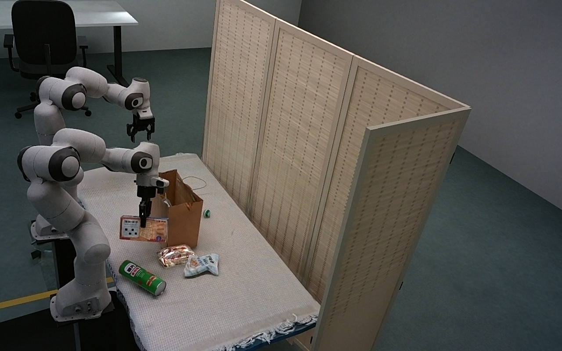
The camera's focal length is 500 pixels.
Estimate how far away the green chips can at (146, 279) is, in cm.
211.0
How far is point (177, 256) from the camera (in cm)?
223.7
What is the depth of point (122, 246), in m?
2.282
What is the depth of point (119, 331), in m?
2.571
